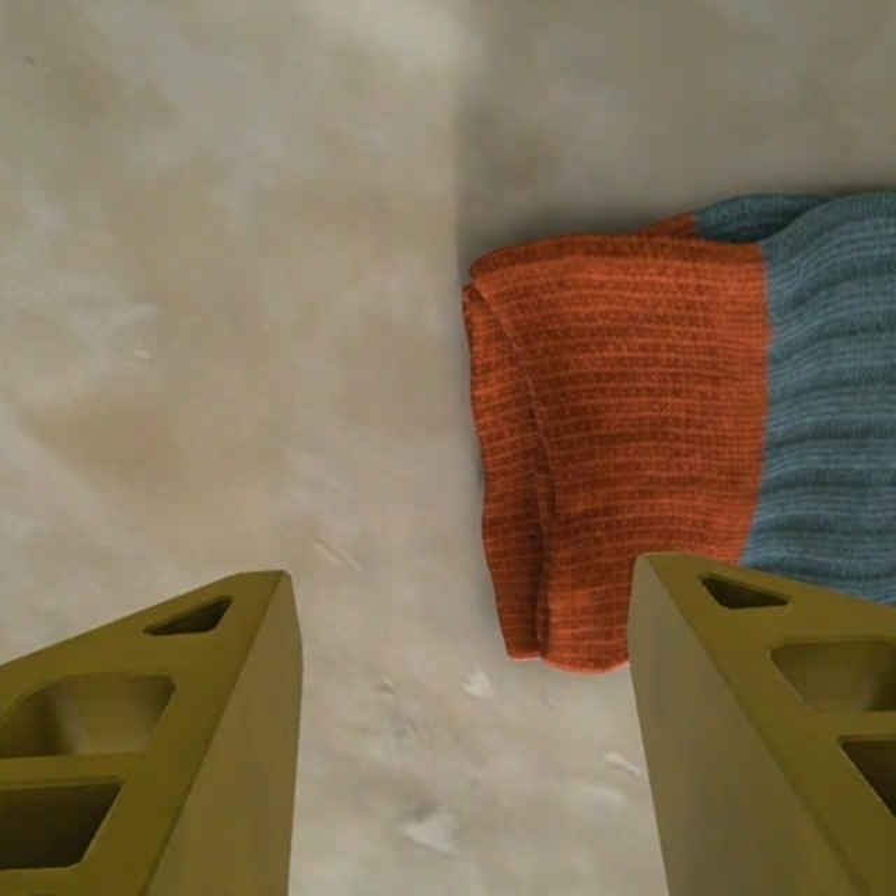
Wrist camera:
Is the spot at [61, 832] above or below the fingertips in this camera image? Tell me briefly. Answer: The spot at [61, 832] appears below the fingertips in the camera image.
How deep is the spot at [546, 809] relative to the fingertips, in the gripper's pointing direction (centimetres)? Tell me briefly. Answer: Still 6.2 cm.
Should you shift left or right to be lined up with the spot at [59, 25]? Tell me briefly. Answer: It's left for the spot at [59, 25].
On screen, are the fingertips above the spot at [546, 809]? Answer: Yes.
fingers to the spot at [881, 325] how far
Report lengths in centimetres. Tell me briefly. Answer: 11.0 cm in a straight line.
